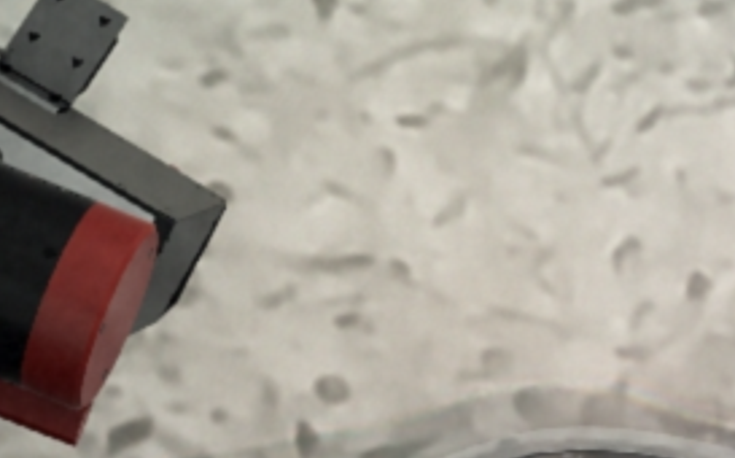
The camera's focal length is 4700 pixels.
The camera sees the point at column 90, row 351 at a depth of 122cm.
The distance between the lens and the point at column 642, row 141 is 173cm.
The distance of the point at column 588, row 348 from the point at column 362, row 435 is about 9cm.
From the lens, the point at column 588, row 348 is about 171cm away.
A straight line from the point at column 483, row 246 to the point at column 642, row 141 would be 7cm long.
